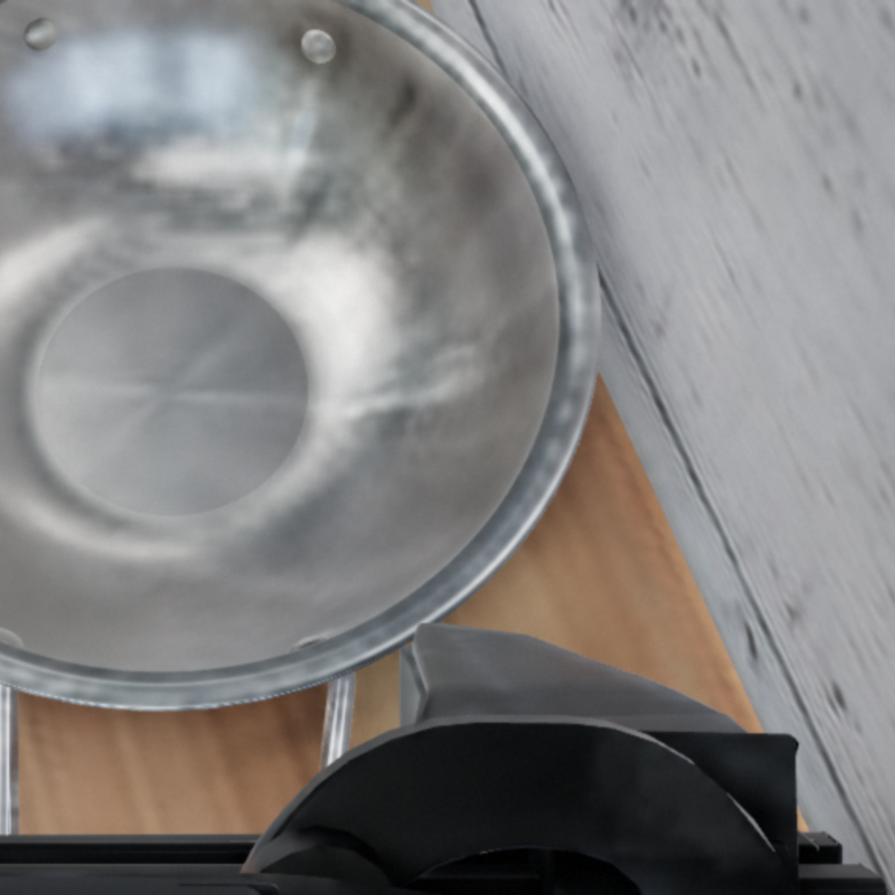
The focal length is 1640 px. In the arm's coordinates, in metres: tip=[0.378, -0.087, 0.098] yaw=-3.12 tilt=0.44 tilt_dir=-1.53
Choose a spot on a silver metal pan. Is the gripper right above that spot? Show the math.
Silver metal pan: pixel (14, 272)
Going straight down, the gripper lands at: (130, 843)
Offset right in the picture ≈ -0.015 m
Offset up in the picture ≈ 0.073 m
Picture right, in the arm's axes = (cos(yaw), sin(yaw)) = (cos(-3.12), sin(-3.12)) = (-1.000, -0.022)
Picture up, in the arm's axes = (-sin(yaw), cos(yaw)) = (0.022, -1.000)
Move = offset right × picture right + offset up × picture up = -0.015 × (-1.000, -0.022) + 0.073 × (0.022, -1.000) = (0.017, -0.073) m
New position = tip + move = (0.378, -0.087) + (0.017, -0.073) = (0.395, -0.160) m
Length of the move = √(0.017² + (-0.073)²) = 0.075 m
Lined up (within 0.02 m)? 0.075 ≥ 0.02, so no
